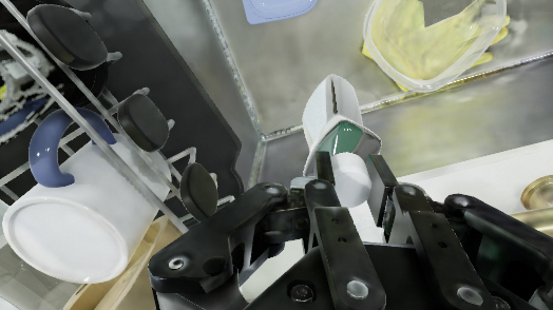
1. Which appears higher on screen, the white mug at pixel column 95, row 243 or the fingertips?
In the photo, the fingertips appear higher than the white mug at pixel column 95, row 243.
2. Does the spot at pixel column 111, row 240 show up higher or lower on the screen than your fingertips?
In the photo, the spot at pixel column 111, row 240 appears lower than the fingertips.
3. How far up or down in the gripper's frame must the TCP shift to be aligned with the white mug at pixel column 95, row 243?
The gripper's vertical error to the white mug at pixel column 95, row 243, expressed in its own frame, is 0.065 meters down.
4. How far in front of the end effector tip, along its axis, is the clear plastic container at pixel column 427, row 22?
The clear plastic container at pixel column 427, row 22 is 0.384 meters ahead.
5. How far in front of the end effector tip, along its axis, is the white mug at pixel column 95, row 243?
The white mug at pixel column 95, row 243 is 0.019 meters ahead.
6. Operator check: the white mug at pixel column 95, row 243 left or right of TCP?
Should be left.
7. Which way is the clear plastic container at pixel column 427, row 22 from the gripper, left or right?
Right.
